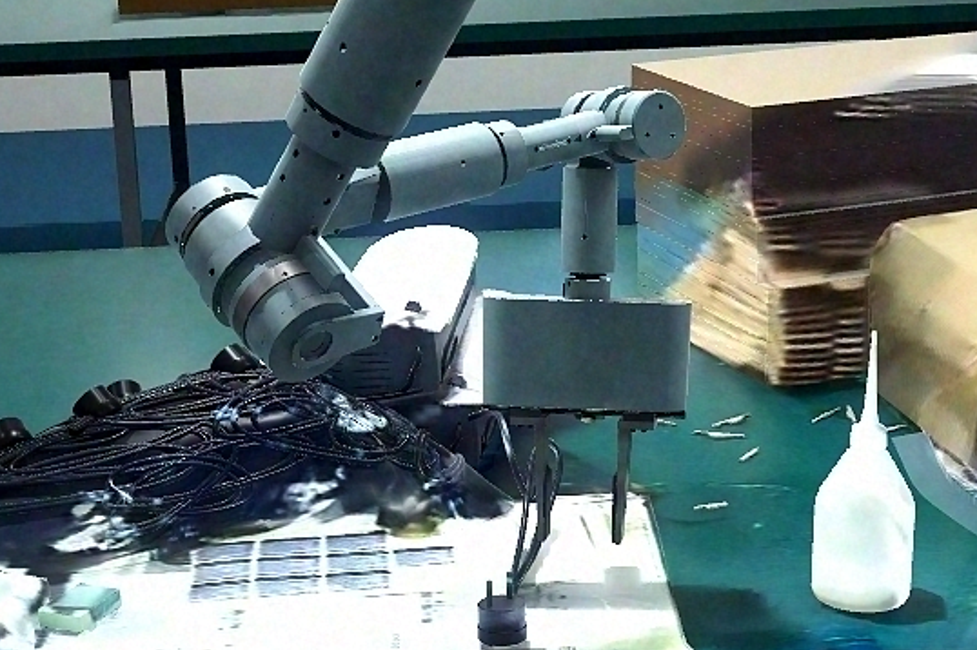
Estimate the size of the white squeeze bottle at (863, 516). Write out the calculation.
Real size: about 12.1 cm
Edges: (858, 611), (868, 452)
Size in pixels = sqrt((868 - 858)^2 + (611 - 452)^2) = 159 px
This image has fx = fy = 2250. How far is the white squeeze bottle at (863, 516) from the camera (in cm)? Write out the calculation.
Depth = focal length * real size / size in pixels = 2250 * 12.1 / 159 = 171.2 cm
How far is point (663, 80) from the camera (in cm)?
238.8
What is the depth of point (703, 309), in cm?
235.7
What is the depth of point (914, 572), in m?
1.76
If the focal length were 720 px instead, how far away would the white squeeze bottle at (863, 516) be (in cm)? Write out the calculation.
Depth = focal length * real size / size in pixels = 720 * 12.1 / 159 = 54.8 cm
